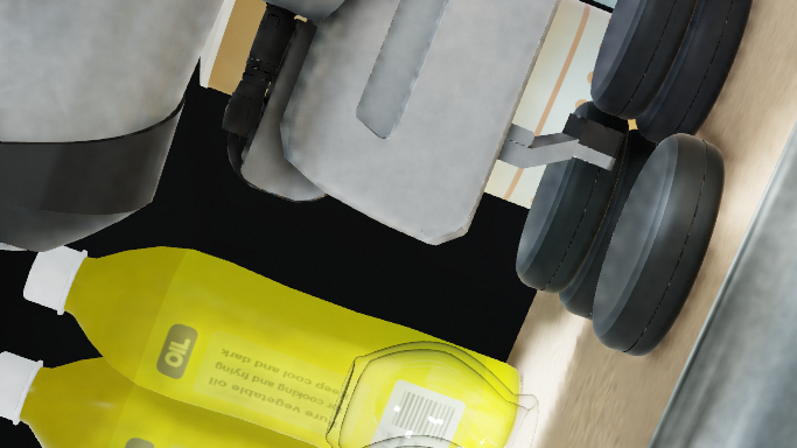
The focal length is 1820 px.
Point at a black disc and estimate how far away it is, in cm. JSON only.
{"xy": [670, 190], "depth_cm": 59.9}
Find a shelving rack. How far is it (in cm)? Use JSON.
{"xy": [729, 424], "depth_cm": 56.6}
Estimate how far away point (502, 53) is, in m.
0.625
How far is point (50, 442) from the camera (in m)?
0.848
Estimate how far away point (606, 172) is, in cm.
69.2
